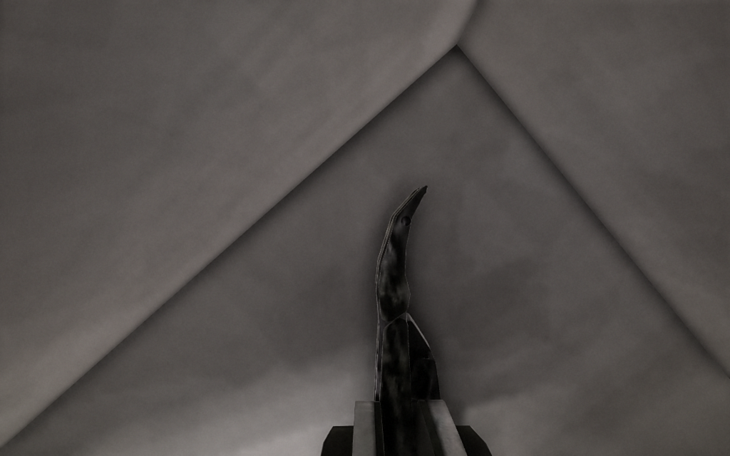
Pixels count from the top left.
Distance of the spot at pixel (420, 434) from the lens? -> Roughly 2.9 in
Distance of the spot at pixel (596, 182) from the lens? -> Roughly 3.3 in
Distance of the spot at pixel (353, 301) from the lens? -> Roughly 3.9 in
Distance of the spot at pixel (549, 281) from the lens? -> Roughly 3.8 in
Distance of the spot at pixel (392, 447) from the lens? -> Roughly 3.2 in
Distance of the spot at pixel (687, 295) from the lens? -> Roughly 3.3 in
